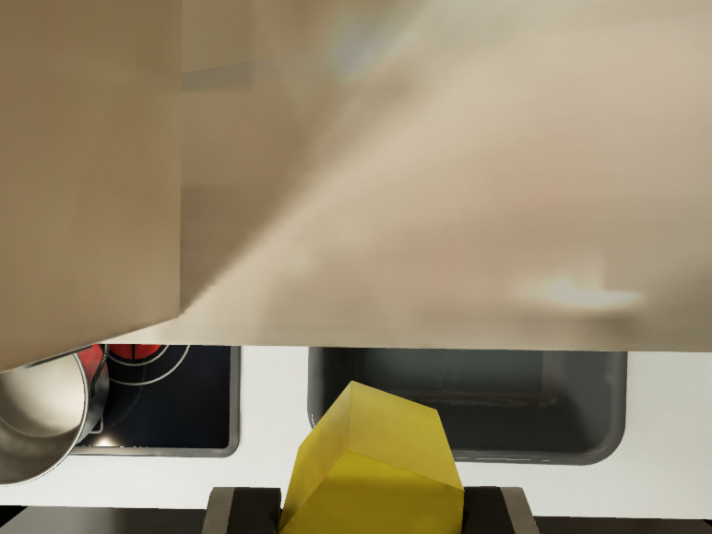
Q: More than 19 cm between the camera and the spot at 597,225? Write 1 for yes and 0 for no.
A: 0
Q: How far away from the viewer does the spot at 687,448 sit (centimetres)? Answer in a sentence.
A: The camera sees the spot at 687,448 at a depth of 40.5 cm.
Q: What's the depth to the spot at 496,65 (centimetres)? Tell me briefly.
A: The spot at 496,65 sits 13.4 cm from the camera.
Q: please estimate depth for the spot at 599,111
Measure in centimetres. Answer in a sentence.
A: The distance from the camera to the spot at 599,111 is 13.5 cm.
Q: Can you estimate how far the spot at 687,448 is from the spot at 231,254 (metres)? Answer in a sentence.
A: The direct distance between the spot at 231,254 and the spot at 687,448 works out to 0.422 m.
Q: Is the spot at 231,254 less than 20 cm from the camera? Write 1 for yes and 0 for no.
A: 1
